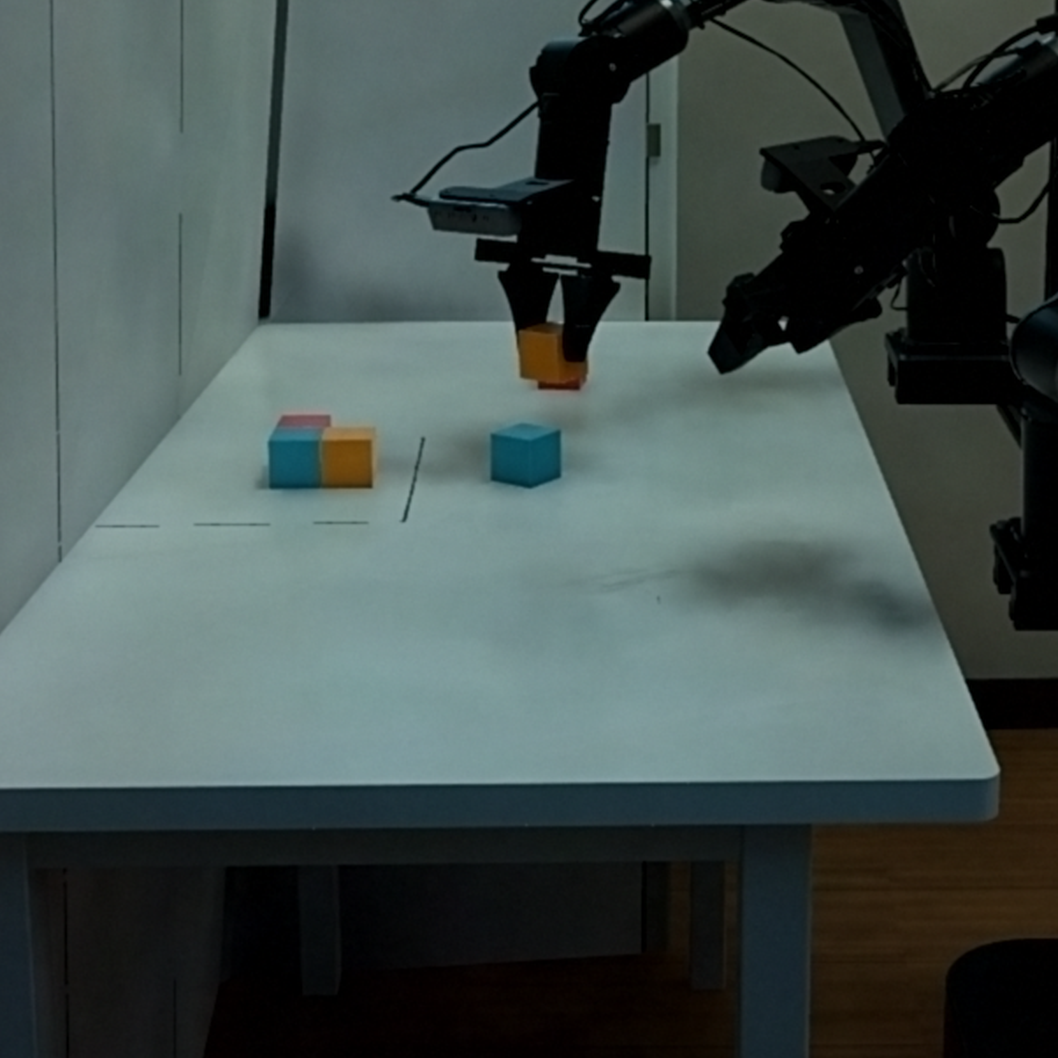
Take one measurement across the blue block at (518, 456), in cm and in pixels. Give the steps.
Physical size ≈ 5.5 cm
Edges: (490, 456), (560, 456)
Size in pixels = 560 − 490 = 70 px
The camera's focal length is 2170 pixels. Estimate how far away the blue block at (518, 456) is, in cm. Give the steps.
Distance = focal length × physical size ÷ size in pixels = 2170 × 5.5 ÷ 70 = 170.5 cm
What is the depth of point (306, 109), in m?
2.27
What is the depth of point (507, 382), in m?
2.05
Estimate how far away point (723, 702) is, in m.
1.27
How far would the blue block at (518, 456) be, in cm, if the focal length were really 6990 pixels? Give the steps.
Distance = focal length × physical size ÷ size in pixels = 6990 × 5.5 ÷ 70 = 549.2 cm
